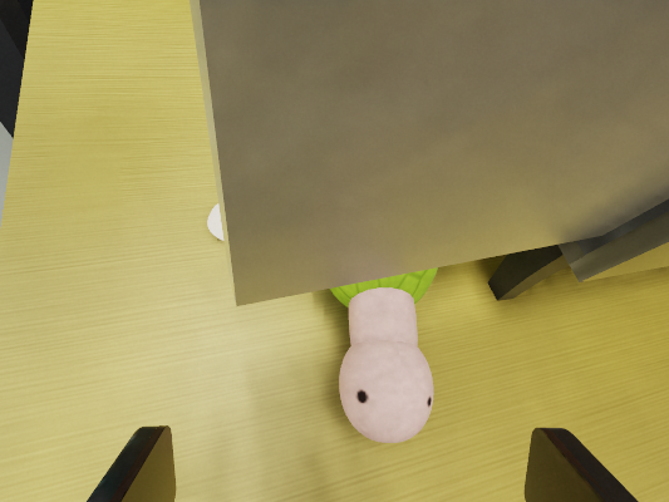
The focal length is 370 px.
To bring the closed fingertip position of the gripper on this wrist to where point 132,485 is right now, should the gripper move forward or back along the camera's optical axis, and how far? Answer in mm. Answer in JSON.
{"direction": "back", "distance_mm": 32}

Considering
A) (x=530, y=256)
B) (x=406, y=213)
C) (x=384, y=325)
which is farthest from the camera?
(x=530, y=256)

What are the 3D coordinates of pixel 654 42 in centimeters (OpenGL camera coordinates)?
(7.7, 5.0, -9.2)

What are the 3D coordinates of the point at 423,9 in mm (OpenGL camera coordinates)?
(16, 43, -66)

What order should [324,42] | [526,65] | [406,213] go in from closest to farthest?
[324,42]
[526,65]
[406,213]

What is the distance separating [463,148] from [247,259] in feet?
0.28

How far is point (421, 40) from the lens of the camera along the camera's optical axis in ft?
0.23

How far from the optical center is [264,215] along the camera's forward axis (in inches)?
4.46

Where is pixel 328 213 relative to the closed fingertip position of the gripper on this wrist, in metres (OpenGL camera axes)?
(-0.005, 0.058, -0.029)

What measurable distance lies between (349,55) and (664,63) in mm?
90

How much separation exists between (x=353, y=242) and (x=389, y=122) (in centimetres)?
6.9

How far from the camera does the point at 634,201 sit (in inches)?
8.20

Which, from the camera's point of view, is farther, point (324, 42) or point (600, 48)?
point (600, 48)

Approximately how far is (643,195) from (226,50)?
23.0cm

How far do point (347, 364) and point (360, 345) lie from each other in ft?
0.05

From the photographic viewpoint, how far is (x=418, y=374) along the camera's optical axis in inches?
9.19

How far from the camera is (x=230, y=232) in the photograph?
117 millimetres

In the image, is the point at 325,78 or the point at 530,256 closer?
the point at 325,78

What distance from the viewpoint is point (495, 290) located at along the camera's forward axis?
0.37m

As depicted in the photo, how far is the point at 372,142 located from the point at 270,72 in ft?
0.12

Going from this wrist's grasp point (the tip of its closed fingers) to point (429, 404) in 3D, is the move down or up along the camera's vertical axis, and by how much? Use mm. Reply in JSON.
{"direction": "down", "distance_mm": 52}

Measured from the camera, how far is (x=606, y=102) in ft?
0.36

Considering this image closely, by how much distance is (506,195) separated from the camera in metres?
0.15

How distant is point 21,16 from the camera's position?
678 mm

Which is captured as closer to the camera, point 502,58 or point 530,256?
point 502,58

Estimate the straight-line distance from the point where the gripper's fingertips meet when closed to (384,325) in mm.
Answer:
156

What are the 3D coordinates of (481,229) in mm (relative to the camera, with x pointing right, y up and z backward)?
(71, 11, -181)
